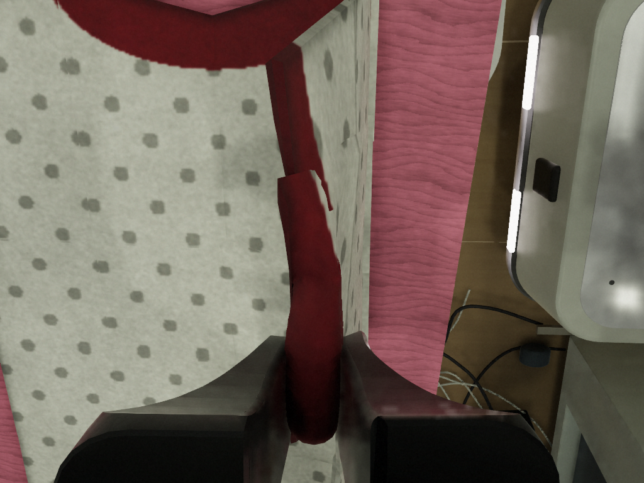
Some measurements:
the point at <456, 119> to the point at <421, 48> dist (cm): 3.8
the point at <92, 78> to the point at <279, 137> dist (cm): 19.7
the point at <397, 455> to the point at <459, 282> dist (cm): 116.5
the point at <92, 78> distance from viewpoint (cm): 27.9
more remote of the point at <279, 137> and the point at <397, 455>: point at <279, 137>
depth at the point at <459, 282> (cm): 119.4
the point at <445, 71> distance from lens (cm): 26.7
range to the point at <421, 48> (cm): 26.4
